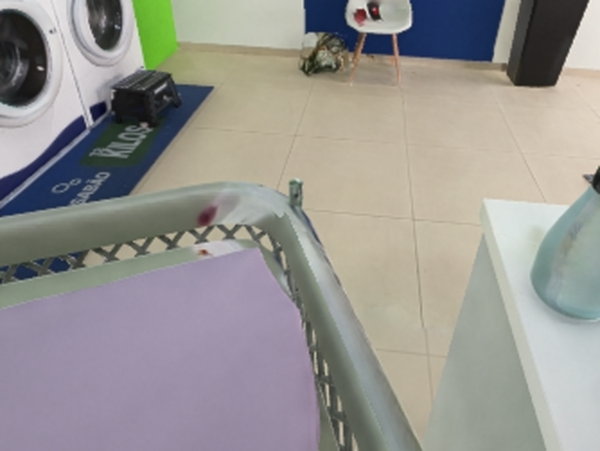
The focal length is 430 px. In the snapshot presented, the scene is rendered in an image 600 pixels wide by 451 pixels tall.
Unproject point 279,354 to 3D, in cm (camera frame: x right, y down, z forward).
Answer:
(-1.4, 12.2, 46.7)

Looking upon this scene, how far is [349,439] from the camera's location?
1.758 feet

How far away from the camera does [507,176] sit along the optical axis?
6.501 feet

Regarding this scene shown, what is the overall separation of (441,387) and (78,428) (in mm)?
647

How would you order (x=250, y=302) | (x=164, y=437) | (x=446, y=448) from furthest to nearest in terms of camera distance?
1. (x=446, y=448)
2. (x=250, y=302)
3. (x=164, y=437)

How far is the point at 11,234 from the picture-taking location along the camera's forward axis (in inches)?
25.57

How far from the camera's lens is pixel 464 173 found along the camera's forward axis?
2009mm

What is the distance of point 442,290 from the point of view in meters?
1.52

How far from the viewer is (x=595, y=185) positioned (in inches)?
14.73

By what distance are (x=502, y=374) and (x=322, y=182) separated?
150.2 cm

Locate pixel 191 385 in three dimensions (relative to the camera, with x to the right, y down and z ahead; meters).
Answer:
(-0.095, 0.141, 0.450)

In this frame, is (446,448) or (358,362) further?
(446,448)

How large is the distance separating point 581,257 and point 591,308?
0.186ft

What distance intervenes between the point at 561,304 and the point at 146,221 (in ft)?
1.85

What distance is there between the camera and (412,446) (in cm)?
41.7

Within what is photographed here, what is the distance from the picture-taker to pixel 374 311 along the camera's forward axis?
146.3 centimetres

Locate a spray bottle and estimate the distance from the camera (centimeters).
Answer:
(573, 290), 41.5 centimeters

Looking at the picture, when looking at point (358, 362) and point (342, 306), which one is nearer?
point (358, 362)
